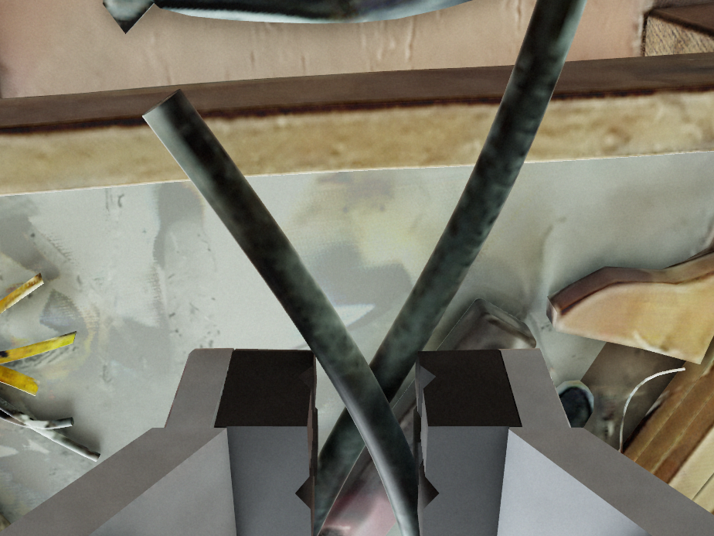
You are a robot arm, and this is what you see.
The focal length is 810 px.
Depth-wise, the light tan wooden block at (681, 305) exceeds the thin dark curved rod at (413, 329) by 264 mm.
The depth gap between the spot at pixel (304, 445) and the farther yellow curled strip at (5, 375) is 274 mm.
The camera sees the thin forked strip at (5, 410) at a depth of 373 mm.
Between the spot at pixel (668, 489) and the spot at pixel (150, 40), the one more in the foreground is the spot at pixel (668, 489).
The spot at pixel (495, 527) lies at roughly 88 mm from the camera.
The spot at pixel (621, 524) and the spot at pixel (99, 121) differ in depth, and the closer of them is the spot at pixel (621, 524).
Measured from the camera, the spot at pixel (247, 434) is 82 mm away.
